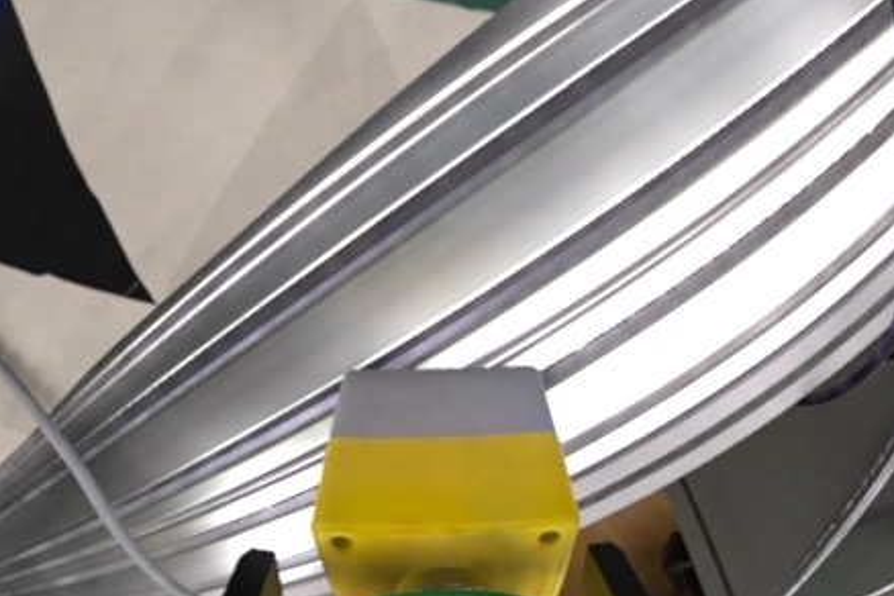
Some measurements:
<question>The push-button box at (431,466): lateral and vertical shift needed to align the TCP? Roughly is fine.</question>
<answer>0 cm left and 3 cm up, then it's aligned.</answer>
<question>how far is the grey cord off the gripper centerline, left or right? Roughly is fine.</question>
<answer>15 cm left.</answer>
<question>Self-check: in my camera frame, up or down to aim at pixel (503,372)?</question>
<answer>Shift up, then it points at pixel (503,372).</answer>
